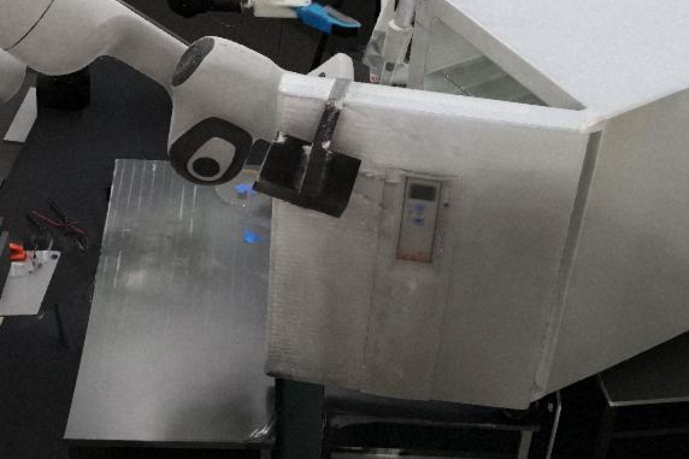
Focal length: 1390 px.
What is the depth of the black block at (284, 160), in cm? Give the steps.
Physical size ≈ 7.2 cm
Opposite edges: (272, 197), (293, 137)
Size in the image = sqrt((293 - 272)^2 + (197 - 137)^2) = 64 px
Depth = focal length * physical size / size in the image = 1390 * 7.2 / 64 = 156.4 cm
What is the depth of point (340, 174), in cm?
147.6
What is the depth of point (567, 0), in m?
1.691
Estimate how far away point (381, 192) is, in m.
1.543
